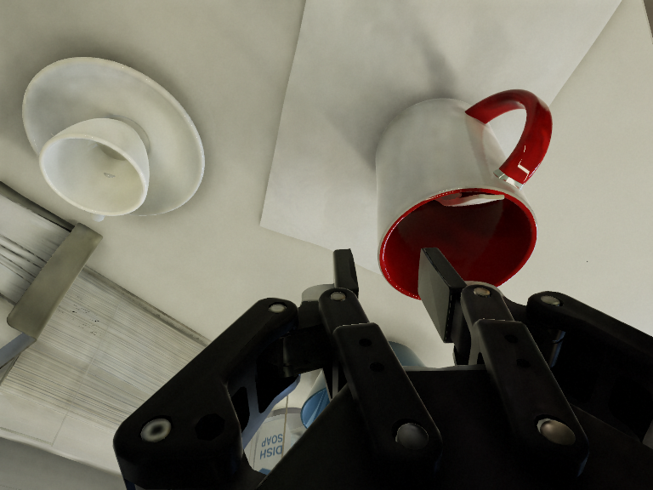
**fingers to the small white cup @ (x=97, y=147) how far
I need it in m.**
roughly 0.239 m

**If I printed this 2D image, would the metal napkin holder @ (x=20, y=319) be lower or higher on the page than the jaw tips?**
lower

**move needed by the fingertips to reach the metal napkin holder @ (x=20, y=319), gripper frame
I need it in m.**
0.235 m to the left, then 0.083 m down, then 0.095 m forward

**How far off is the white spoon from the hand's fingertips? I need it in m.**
roughly 0.054 m

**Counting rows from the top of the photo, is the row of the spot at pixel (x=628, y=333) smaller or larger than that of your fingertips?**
larger

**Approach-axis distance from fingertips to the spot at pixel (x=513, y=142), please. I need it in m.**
roughly 0.152 m

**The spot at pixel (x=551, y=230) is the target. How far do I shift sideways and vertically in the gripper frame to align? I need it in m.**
0.183 m to the right, then 0.055 m down

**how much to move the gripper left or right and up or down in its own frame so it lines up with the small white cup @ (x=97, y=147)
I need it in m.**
0.185 m to the left, then 0.026 m up

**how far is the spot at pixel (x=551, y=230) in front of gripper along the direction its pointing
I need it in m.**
roughly 0.182 m

